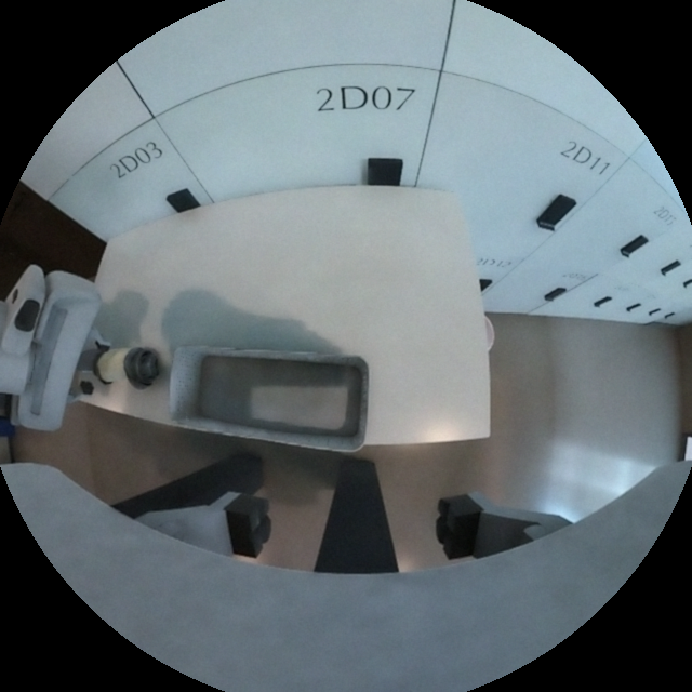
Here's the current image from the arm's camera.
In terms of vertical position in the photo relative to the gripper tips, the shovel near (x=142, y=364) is further up.
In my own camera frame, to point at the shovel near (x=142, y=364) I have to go up.
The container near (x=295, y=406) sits 31 centimetres from the camera.
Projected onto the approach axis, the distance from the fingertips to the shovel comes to 19 centimetres.
